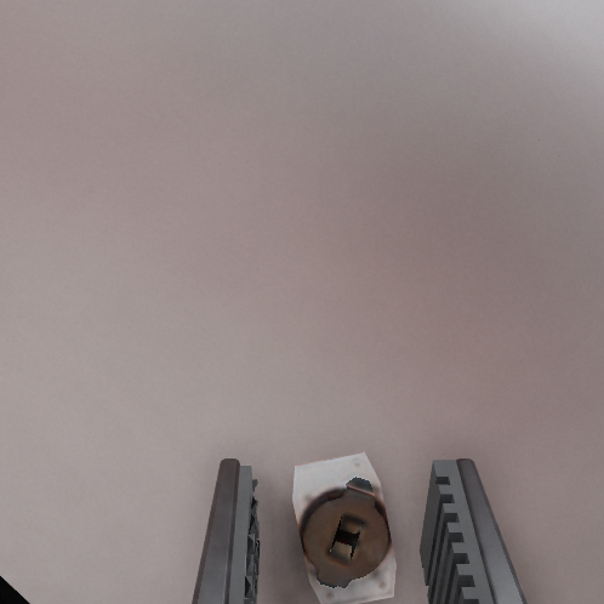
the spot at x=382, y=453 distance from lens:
148 mm
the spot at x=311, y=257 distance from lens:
146 mm
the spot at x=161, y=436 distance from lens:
147 mm
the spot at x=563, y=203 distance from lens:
147 mm
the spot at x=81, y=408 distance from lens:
147 mm
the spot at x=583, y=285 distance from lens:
147 mm
